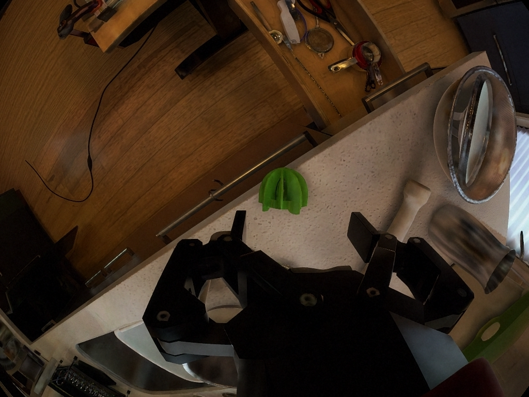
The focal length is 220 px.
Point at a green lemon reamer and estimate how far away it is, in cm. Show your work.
Position in the image: (292, 198)
Endpoints: (259, 188), (308, 192)
Size in pixels = √((308 - 259)² + (192 - 188)²) = 49 px
Physical size ≈ 5.8 cm
Distance = focal length × physical size / size in pixels = 220 × 5.8 / 49 = 26.0 cm
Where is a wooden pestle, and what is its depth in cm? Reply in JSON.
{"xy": [400, 224], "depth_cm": 28.2}
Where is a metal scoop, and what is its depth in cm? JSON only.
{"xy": [276, 34], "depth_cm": 45.7}
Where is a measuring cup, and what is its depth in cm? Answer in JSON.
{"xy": [369, 56], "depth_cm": 45.5}
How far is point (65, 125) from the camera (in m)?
1.044
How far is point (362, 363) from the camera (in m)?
0.034
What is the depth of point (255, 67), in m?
1.012
